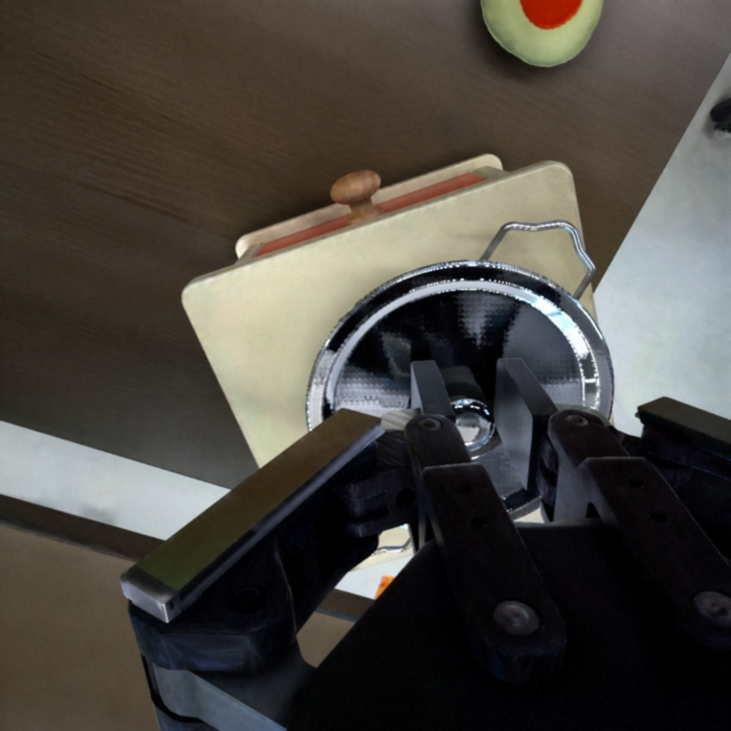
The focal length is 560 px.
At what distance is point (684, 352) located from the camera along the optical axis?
1127 mm

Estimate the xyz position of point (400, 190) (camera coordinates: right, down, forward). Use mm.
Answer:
(18, -91, 290)

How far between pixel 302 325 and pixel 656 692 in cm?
16.7

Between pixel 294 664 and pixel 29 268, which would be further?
pixel 29 268

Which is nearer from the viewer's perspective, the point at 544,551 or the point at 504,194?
the point at 544,551

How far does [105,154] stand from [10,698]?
0.894 feet

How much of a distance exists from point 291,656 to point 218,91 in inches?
10.80

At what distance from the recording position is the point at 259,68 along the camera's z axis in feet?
0.901

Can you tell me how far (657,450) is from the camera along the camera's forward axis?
0.115 meters

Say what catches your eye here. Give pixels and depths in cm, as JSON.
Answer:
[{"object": "silver pot", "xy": [559, 223], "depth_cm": 17.3}]

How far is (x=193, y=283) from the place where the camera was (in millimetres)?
206

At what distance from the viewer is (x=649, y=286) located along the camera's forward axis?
1.069m

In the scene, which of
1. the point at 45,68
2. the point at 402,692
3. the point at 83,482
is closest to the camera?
the point at 402,692

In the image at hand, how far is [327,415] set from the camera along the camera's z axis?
180mm

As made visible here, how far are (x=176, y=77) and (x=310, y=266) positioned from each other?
0.148 m

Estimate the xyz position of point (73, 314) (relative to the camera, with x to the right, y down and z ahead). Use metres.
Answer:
(-0.170, -0.030, 0.323)

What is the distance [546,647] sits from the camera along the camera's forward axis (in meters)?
0.065

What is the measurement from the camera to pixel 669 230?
3.367 ft
